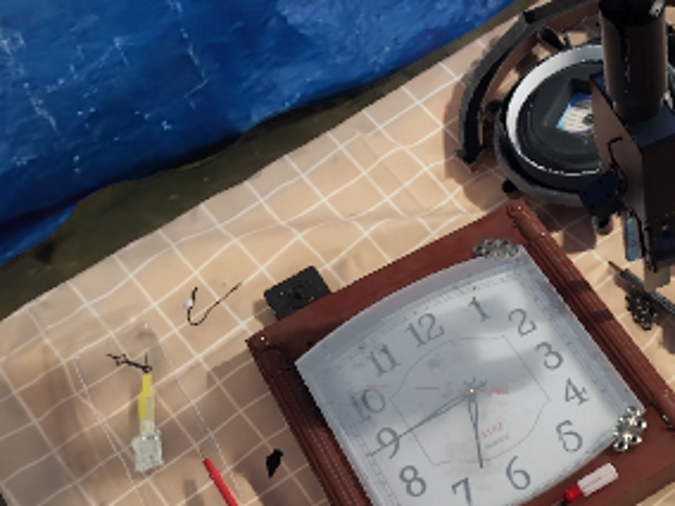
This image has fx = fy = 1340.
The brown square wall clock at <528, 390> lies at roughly 3.8 feet from the camera.
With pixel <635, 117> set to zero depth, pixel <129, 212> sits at 4.0 feet.
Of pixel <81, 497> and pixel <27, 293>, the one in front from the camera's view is pixel <81, 497>.
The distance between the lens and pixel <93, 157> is 7.2 feet.
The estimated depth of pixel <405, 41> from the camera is 7.4 feet.
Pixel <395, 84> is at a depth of 7.4 feet.
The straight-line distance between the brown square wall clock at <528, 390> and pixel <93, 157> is 4.0 feet.
